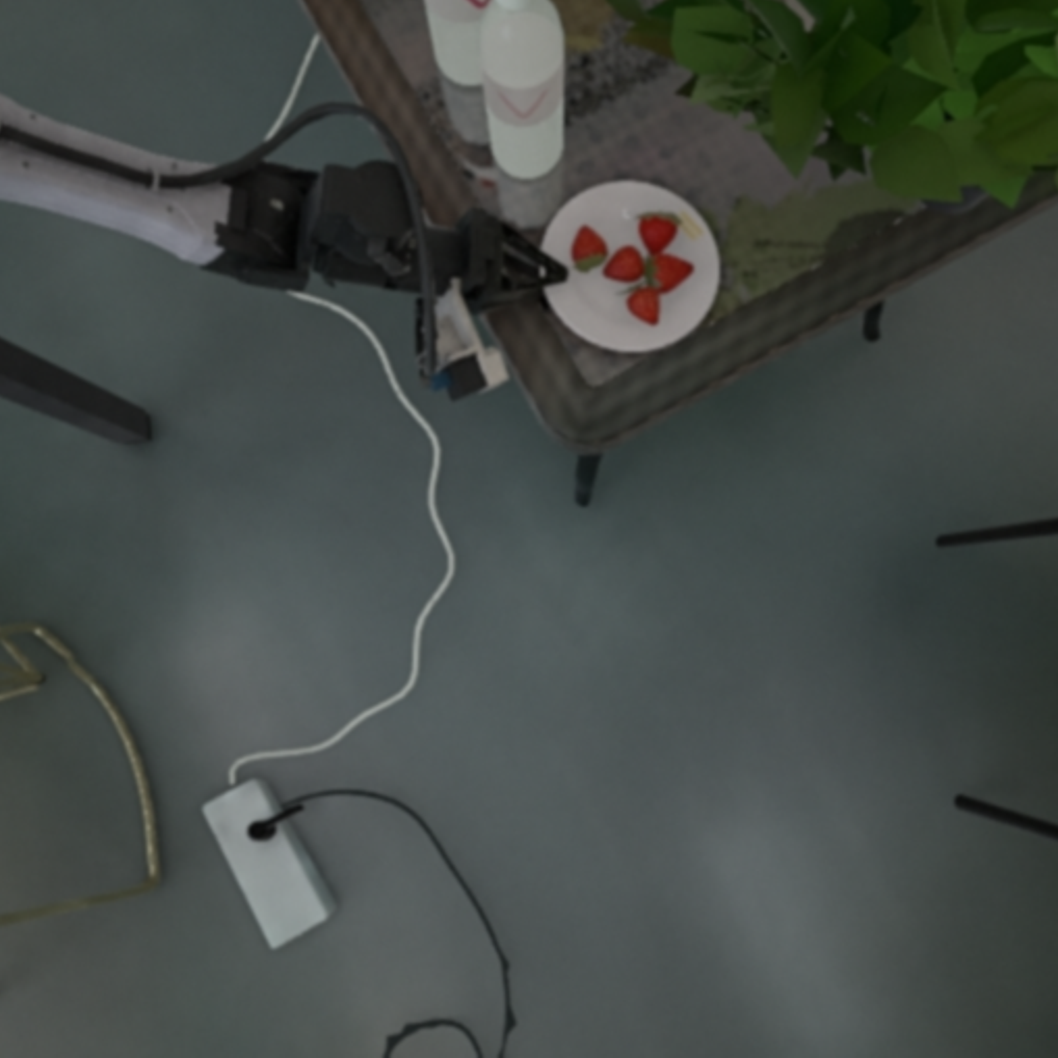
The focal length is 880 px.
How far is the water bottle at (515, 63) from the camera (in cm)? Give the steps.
Real span ≈ 6.2 cm
Endpoints: (480, 63), (562, 63)
Apparent span = 562 - 480 = 82 px
Depth = focal length × real span / apparent span = 880 × 6.2 / 82 = 66.5 cm
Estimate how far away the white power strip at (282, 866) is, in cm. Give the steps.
Real span ≈ 23.0 cm
Endpoints: (241, 785), (312, 926)
Apparent span = √((312 - 241)² + (926 - 785)²) = 158 px
Depth = focal length × real span / apparent span = 880 × 23.0 / 158 = 128.1 cm
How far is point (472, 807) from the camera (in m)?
1.35
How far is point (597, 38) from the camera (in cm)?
83.6
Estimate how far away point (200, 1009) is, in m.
1.33
